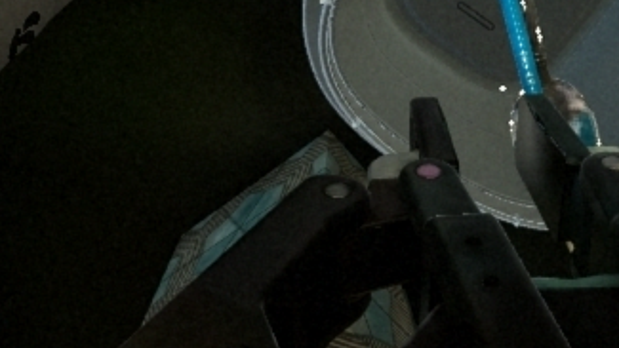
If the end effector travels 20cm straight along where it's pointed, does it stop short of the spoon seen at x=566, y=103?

Nope.

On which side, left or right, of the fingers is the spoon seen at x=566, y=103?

Right.

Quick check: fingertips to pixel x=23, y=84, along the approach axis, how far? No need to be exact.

15cm.

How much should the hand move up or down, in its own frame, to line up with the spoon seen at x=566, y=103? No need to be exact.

3cm down.

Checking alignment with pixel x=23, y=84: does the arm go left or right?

Left.

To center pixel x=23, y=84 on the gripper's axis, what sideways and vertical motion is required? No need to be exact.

20cm left, 4cm down.

